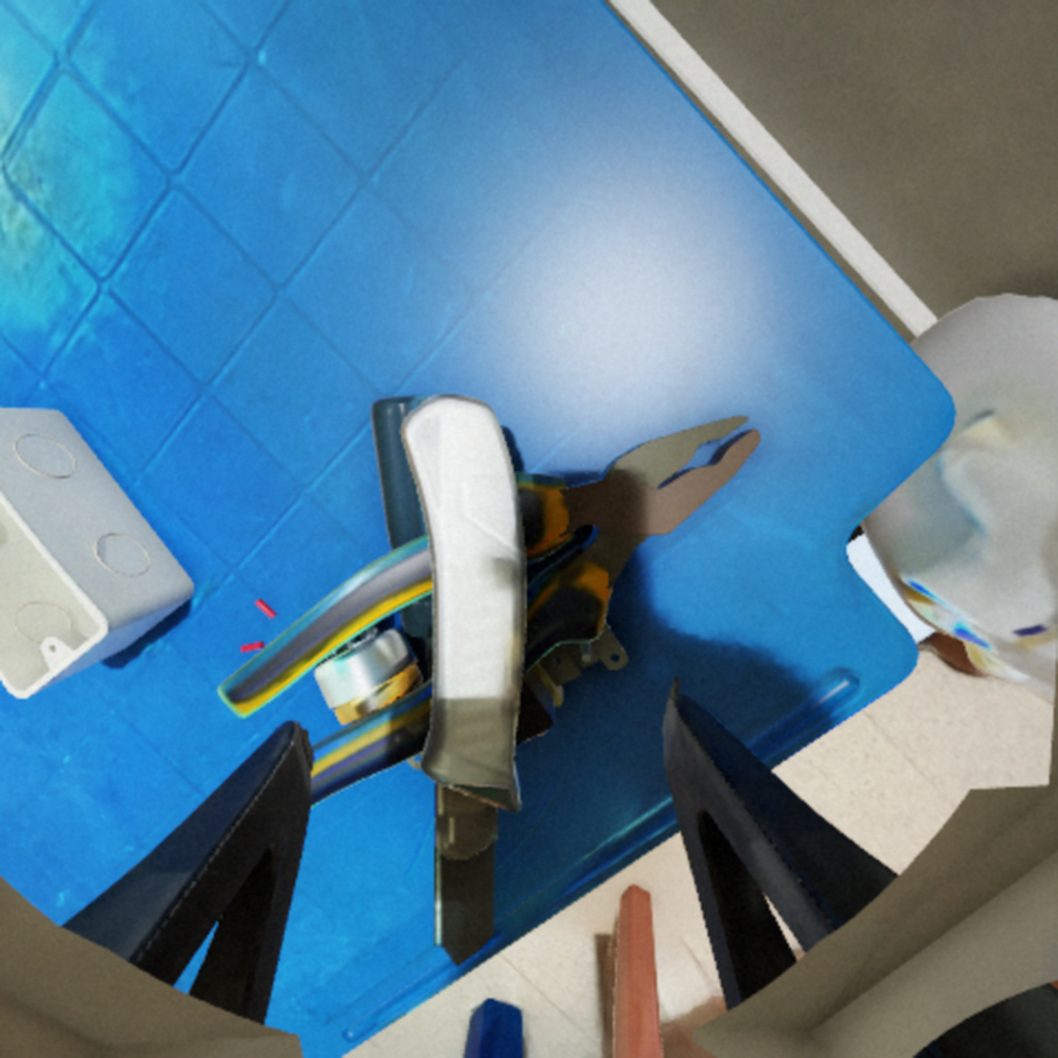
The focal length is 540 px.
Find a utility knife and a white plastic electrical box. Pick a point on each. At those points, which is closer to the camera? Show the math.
Utility knife: at (494, 618), depth: about 16.3 cm
White plastic electrical box: at (89, 591), depth: about 19.7 cm
Comparison: 16.3 < 19.7
Closer: utility knife
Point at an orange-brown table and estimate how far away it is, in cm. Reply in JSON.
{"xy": [631, 931], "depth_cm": 73.6}
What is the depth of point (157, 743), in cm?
26.1
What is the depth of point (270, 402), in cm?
21.8
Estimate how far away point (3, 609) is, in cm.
22.0
